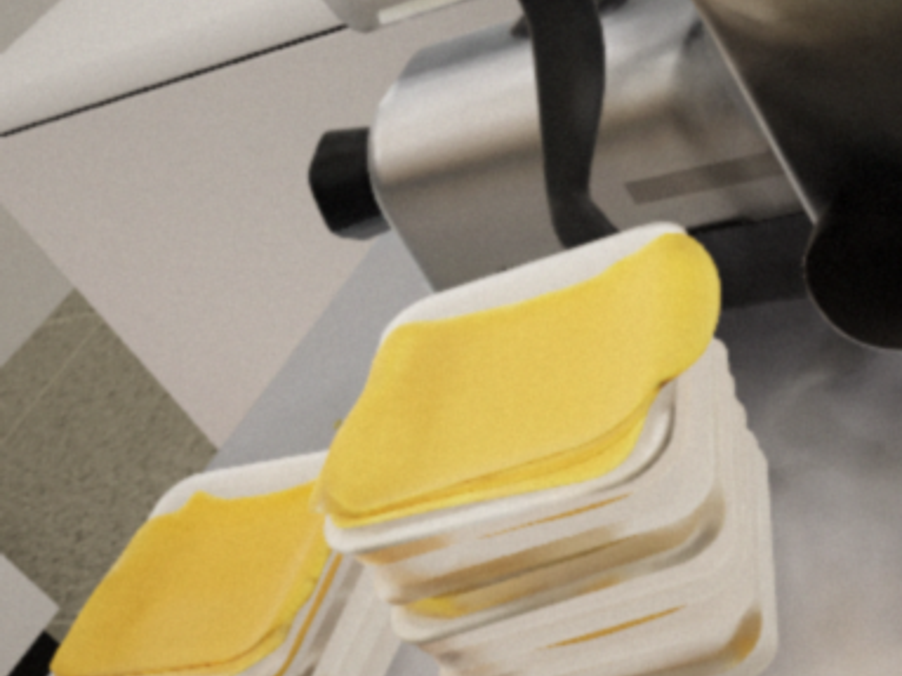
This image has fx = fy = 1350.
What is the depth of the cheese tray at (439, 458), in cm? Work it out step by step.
Physical size: about 14.7 cm
Edge pixels: (325, 458), (715, 327)
Apparent size = sqrt((715 - 325)^2 + (458 - 327)^2) = 411 px
Distance from the camera = focal length * physical size / apparent size = 1350 * 14.7 / 411 = 48.3 cm
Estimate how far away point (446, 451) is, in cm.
46.7
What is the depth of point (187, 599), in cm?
58.2
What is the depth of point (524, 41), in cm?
68.3
